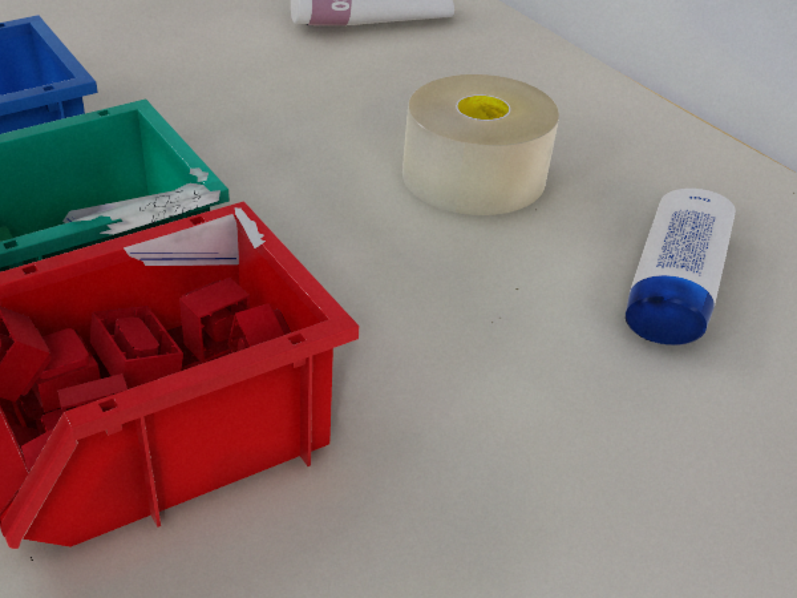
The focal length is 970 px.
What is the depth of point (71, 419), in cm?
39.6
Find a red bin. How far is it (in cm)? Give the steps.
Position in the image: (218, 433)
Endpoints: (117, 237), (193, 498)
Size in pixels = sqrt((193 - 117)^2 + (498 - 237)^2) = 272 px
Real size: about 13.5 cm
Depth = focal length * real size / size in pixels = 970 * 13.5 / 272 = 48.1 cm
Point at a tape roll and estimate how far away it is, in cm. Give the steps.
Position in the image: (486, 142)
Endpoints: (405, 137), (552, 152)
Size in pixels = sqrt((552 - 405)^2 + (152 - 137)^2) = 148 px
Real size: about 9.7 cm
Depth = focal length * real size / size in pixels = 970 * 9.7 / 148 = 63.6 cm
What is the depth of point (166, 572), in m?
0.44
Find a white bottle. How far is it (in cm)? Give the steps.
Position in the image: (696, 213)
Endpoints: (648, 234), (726, 251)
Size in pixels = sqrt((726 - 648)^2 + (251 - 234)^2) = 80 px
Real size: about 4.6 cm
Depth = focal length * real size / size in pixels = 970 * 4.6 / 80 = 55.8 cm
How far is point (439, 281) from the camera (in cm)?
59.7
